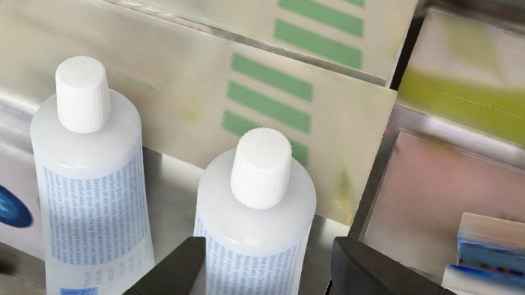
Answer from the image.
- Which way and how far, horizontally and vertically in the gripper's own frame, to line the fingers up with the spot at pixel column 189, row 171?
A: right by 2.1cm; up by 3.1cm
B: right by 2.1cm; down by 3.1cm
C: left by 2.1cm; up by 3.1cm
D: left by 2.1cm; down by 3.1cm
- D
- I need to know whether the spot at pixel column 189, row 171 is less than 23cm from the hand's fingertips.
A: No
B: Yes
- B
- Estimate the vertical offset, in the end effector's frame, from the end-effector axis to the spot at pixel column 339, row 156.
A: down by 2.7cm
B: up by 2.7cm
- A
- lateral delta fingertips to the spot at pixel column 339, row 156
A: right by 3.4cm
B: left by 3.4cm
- A
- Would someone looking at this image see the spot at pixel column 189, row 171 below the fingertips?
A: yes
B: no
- B
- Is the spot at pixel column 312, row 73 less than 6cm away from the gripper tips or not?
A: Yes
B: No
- B
